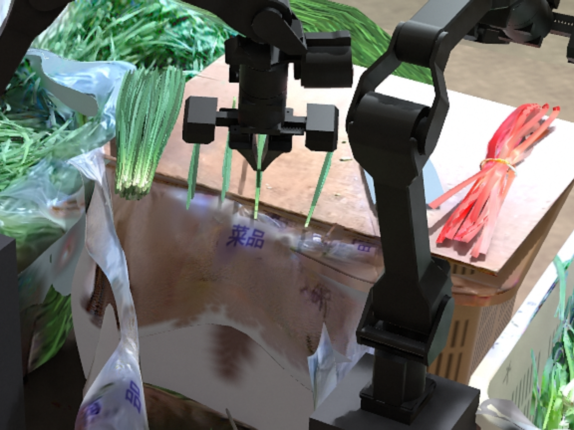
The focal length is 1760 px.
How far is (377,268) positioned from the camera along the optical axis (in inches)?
86.04

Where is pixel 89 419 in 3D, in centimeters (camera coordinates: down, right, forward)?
(25.2, -24.3, 215.8)

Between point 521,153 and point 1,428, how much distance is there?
30.93 inches

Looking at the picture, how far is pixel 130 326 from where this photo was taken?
7.385 feet

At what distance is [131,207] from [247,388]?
28.8 cm

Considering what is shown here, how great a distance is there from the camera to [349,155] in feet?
7.80

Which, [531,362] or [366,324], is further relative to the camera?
[531,362]

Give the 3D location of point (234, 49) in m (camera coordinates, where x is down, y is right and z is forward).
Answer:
(-0.190, -0.060, 2.016)

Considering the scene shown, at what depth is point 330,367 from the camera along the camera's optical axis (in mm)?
2166

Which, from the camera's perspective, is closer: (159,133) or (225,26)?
(159,133)

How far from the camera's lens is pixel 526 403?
7.112 feet

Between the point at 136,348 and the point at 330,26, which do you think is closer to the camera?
the point at 136,348

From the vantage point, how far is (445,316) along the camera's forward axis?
6.032 ft

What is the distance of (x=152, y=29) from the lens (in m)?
3.20

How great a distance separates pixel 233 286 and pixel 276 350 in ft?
0.33

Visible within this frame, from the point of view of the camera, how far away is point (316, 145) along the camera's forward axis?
2109mm

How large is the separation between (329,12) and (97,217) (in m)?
1.18
